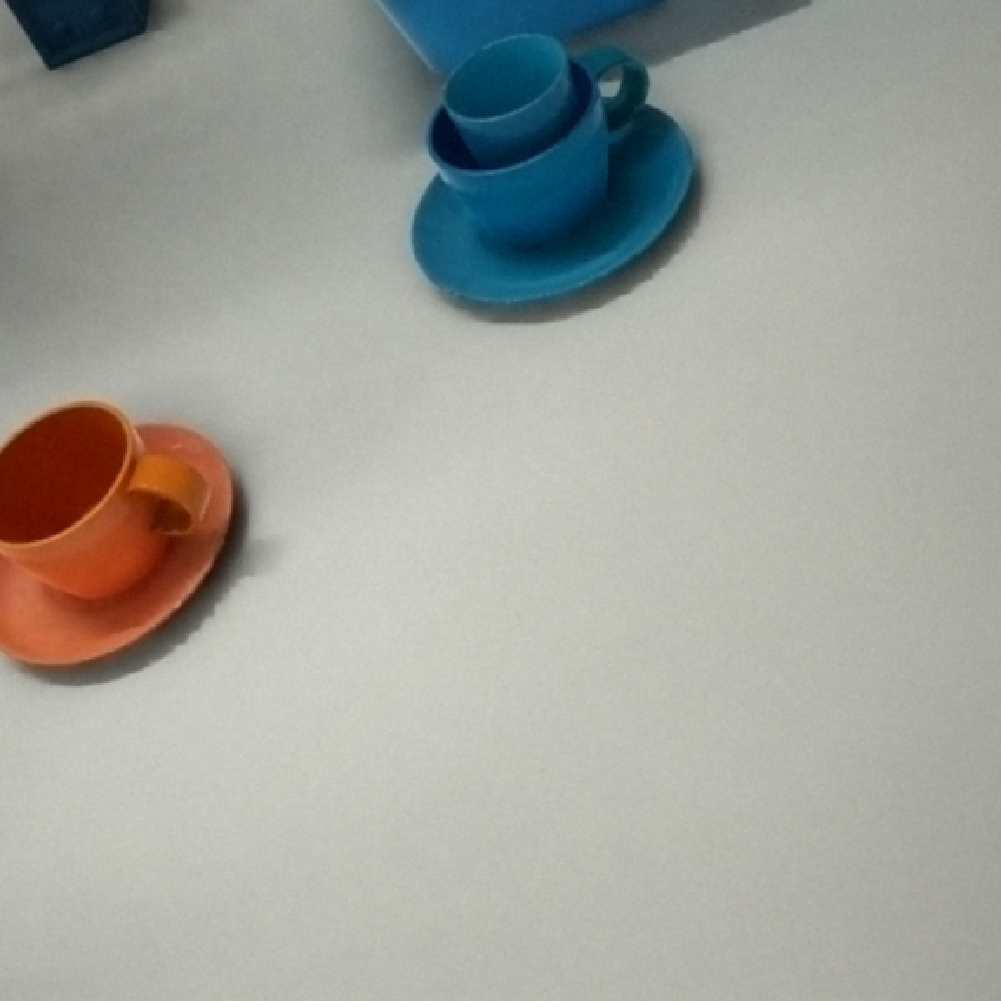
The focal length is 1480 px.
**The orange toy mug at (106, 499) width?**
about 64 millimeters

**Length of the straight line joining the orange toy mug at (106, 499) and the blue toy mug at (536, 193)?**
about 168 millimeters

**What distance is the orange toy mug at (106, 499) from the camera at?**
about 447 millimeters

